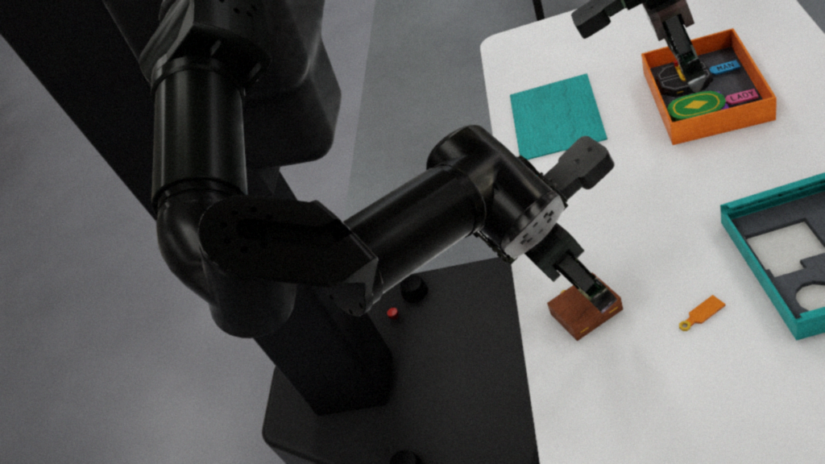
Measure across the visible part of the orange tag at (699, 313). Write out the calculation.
Actual span: about 6.8 cm
Endpoints: (680, 329), (719, 299)
Span in the image = sqrt((719 - 680)^2 + (329 - 299)^2) = 49 px
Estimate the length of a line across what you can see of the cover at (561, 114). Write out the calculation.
Actual span: about 15.4 cm
Endpoints: (514, 127), (597, 106)
Span in the image = sqrt((597 - 514)^2 + (127 - 106)^2) = 86 px
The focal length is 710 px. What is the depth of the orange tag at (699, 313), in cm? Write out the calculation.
Distance = focal length * actual span / span in the image = 710 * 6.8 / 49 = 98.5 cm
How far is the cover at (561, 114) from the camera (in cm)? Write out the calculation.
Distance = focal length * actual span / span in the image = 710 * 15.4 / 86 = 127.1 cm
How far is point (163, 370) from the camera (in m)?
2.328
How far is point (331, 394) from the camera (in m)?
1.536
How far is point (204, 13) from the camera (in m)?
0.681
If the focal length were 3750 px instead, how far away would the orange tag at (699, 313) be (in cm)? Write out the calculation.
Distance = focal length * actual span / span in the image = 3750 * 6.8 / 49 = 520.4 cm
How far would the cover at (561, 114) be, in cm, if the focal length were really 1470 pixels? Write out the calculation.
Distance = focal length * actual span / span in the image = 1470 * 15.4 / 86 = 263.2 cm
